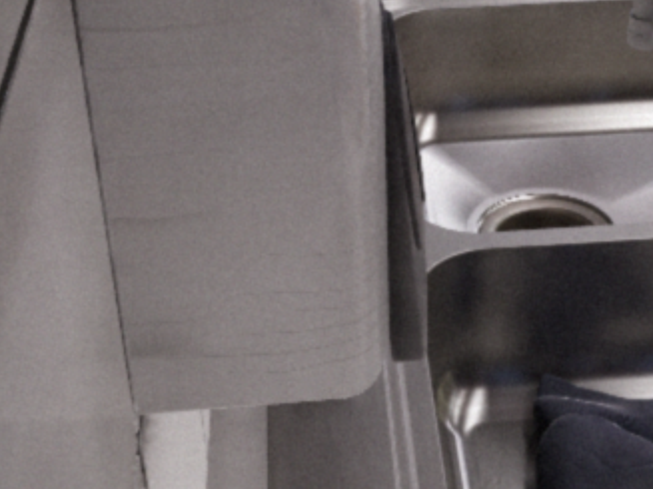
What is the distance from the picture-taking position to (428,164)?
50.80 inches

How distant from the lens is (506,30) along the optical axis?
129.9 centimetres

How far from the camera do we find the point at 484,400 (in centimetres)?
101.3

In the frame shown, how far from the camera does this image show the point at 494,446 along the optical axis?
0.984 metres

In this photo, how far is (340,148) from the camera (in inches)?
18.27

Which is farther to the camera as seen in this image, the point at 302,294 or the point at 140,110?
the point at 302,294

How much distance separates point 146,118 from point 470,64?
0.893 m

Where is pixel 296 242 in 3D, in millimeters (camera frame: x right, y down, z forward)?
(-10, -1, 484)

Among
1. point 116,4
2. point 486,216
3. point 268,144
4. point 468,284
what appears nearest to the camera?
point 116,4

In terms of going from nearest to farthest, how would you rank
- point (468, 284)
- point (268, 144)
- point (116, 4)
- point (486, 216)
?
point (116, 4) → point (268, 144) → point (468, 284) → point (486, 216)

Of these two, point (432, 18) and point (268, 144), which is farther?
point (432, 18)

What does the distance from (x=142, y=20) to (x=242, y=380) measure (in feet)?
0.479

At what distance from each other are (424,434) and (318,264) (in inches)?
13.80

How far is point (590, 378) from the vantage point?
1016mm

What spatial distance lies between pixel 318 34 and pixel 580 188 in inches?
33.28

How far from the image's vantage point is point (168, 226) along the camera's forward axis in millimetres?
477

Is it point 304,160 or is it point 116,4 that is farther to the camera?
point 304,160

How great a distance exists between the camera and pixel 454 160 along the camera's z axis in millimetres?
1297

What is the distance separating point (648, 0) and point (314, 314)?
13.99 inches

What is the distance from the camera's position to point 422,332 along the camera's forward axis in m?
0.547

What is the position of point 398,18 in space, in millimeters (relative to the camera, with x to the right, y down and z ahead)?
(65, -205, 1275)

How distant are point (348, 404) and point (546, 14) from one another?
0.584 metres

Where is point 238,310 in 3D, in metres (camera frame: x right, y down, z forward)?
(-0.031, 0.023, 0.499)
